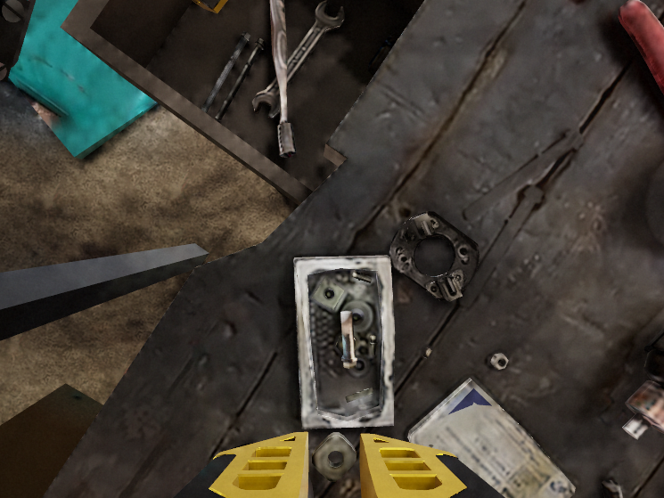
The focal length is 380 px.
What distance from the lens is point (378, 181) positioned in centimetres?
19.4

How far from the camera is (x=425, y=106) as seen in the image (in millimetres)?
193

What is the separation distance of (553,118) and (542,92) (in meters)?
0.015

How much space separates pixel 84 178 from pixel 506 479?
101.8 centimetres

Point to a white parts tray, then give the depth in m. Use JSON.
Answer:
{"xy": [332, 379], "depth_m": 0.192}

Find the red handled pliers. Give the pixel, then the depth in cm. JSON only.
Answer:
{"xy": [635, 11], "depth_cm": 18.4}

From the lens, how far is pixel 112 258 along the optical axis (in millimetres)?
527

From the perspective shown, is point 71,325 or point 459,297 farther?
point 71,325

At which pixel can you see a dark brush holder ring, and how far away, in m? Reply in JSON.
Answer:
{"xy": [453, 281], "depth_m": 0.191}

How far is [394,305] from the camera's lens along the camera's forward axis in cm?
19.8

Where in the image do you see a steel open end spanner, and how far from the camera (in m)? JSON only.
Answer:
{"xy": [325, 23], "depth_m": 0.295}

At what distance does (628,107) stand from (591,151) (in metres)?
0.030

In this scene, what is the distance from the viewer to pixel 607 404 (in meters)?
0.208

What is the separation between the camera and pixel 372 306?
19.2cm

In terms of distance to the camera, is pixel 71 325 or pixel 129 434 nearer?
pixel 129 434

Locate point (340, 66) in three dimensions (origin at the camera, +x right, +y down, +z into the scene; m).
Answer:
(0.006, -0.145, 0.302)

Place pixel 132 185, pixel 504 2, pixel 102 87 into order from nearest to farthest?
pixel 504 2 < pixel 102 87 < pixel 132 185

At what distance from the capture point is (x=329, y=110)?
30.3cm

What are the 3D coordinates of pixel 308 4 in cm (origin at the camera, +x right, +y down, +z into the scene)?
(-1.8, -19.2, 29.8)

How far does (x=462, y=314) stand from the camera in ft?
0.658

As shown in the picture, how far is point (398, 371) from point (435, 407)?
0.091 ft
